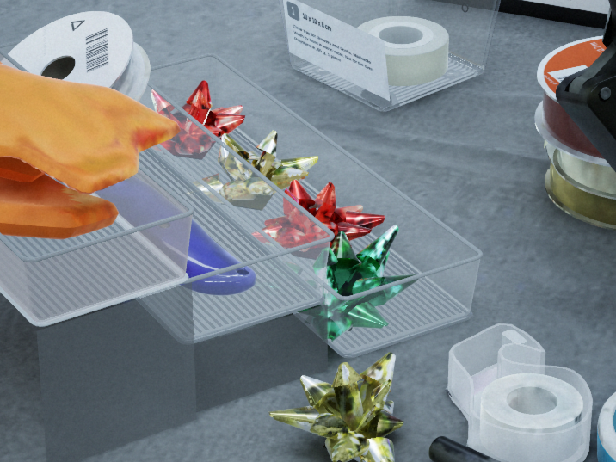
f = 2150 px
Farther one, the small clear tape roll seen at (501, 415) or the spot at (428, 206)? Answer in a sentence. The spot at (428, 206), it's more distant.
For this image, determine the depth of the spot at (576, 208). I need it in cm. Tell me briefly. Approximately 106.9 centimeters.
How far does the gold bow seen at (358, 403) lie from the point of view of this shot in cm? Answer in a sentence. Its depth is about 90.4 centimeters.
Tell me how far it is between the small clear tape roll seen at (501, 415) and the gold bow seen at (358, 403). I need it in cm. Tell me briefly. approx 6.2 centimeters
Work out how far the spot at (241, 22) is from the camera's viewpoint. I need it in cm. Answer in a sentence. The spot at (241, 22) sits about 127.9 centimeters away.
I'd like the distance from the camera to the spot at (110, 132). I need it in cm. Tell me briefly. Looks like 89.7 centimeters.
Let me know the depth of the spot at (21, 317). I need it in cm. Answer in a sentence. It's roughly 99.0 centimeters from the lens.
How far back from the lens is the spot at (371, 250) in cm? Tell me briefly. About 99.0 centimeters.
